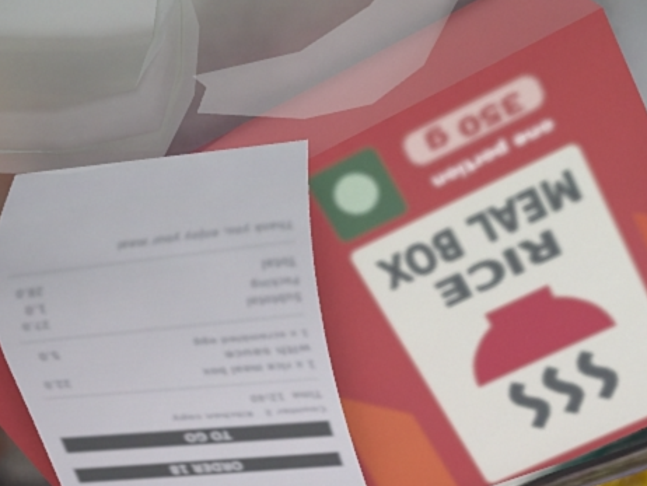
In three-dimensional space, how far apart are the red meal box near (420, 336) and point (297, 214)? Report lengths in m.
0.047
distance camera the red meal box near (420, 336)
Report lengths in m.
0.252
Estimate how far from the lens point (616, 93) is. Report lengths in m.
0.224
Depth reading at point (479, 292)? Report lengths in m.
0.246
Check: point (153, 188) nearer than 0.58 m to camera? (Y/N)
Y
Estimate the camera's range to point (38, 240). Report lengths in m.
0.238
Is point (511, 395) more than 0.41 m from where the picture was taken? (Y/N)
N
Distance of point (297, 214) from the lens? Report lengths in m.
0.233
